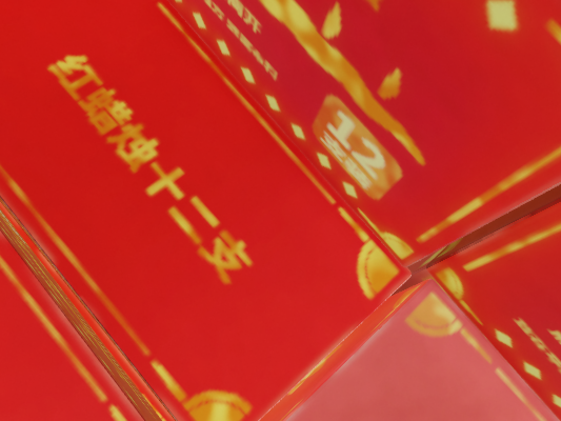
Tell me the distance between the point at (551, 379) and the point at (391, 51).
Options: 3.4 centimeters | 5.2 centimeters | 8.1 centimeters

8.1 centimeters

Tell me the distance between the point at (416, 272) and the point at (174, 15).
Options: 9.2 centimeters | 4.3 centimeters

9.2 centimeters

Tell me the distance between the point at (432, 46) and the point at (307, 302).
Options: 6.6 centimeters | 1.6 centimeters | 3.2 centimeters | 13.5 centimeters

6.6 centimeters

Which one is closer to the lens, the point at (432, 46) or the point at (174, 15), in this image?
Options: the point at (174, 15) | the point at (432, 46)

the point at (432, 46)

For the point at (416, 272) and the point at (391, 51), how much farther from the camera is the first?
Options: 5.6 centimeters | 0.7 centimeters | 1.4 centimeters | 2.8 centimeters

5.6 centimeters

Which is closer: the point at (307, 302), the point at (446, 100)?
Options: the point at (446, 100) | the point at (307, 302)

the point at (446, 100)

